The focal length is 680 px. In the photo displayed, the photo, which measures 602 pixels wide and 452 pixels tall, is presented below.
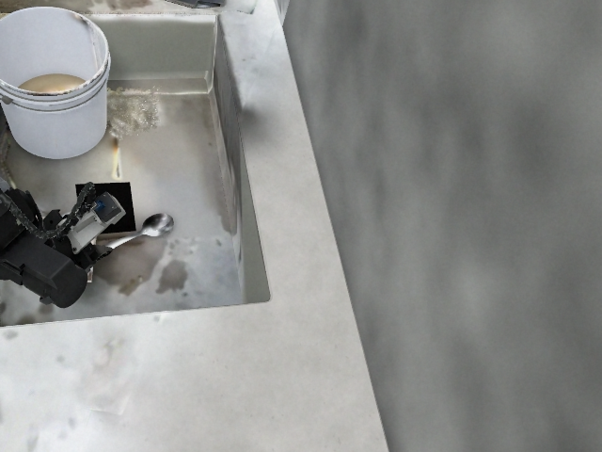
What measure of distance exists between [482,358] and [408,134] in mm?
269

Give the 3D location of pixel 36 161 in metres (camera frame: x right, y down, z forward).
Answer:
(-0.454, -0.110, 1.160)

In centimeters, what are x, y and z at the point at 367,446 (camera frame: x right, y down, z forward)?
(8.6, 28.6, 87.7)

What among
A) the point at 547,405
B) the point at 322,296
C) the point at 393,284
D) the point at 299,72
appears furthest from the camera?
the point at 299,72

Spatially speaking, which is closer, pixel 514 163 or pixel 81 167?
pixel 514 163

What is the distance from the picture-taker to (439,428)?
74.9 cm

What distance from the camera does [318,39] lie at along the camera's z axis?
3.456 ft

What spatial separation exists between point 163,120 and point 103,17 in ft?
0.675

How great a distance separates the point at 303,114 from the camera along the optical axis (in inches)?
44.74

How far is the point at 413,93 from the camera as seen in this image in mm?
764

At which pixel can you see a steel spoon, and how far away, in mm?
[156,229], 1142 mm

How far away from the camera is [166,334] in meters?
0.894

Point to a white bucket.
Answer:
(44, 51)

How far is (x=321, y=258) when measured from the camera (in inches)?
39.51

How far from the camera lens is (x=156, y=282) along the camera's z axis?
1.097 meters

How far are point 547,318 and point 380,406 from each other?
15.44 inches

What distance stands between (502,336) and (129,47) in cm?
89.7

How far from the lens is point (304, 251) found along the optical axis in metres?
1.003
